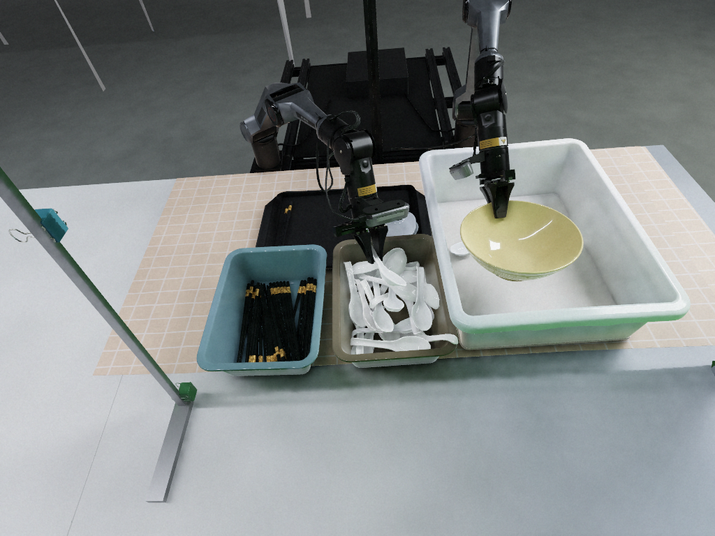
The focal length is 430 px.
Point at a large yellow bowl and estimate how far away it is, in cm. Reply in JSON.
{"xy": [503, 246], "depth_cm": 87.6}
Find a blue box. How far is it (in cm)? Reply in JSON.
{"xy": [216, 339], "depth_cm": 82.9}
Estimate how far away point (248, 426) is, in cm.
78.0
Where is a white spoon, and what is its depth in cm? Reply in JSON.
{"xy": [389, 278], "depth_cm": 83.5}
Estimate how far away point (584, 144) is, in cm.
100.8
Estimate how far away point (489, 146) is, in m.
0.84
